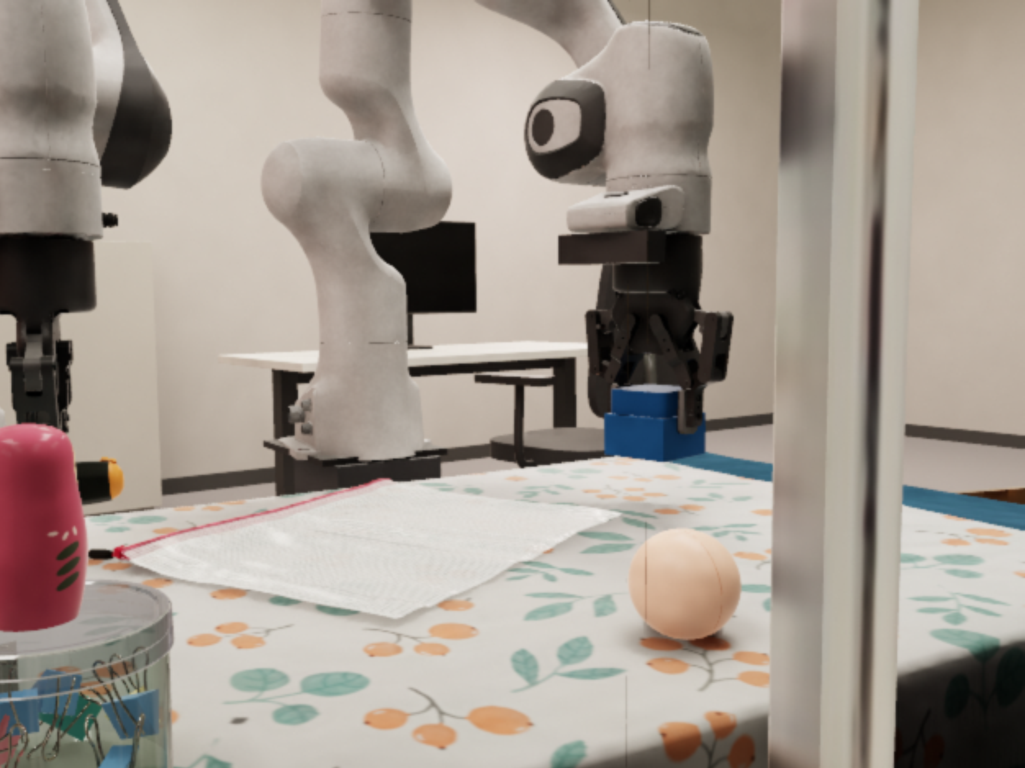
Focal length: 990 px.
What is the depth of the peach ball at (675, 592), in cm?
53.6
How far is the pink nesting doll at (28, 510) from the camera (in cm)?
36.0
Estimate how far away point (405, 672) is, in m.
0.505
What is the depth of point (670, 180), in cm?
80.9
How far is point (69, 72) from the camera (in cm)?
62.0
